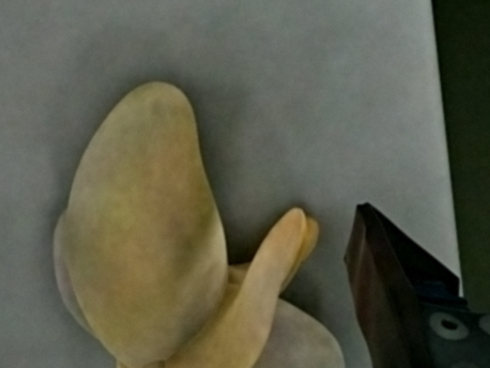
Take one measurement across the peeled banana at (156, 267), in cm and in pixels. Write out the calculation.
Actual size ~ 7.7 cm
Edges: (57, 286), (317, 237)
Size in pixels = sqrt((317 - 57)**2 + (286 - 237)**2) = 265 px
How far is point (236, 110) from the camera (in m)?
0.19
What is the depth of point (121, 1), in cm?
18.1
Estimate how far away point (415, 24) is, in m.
0.18
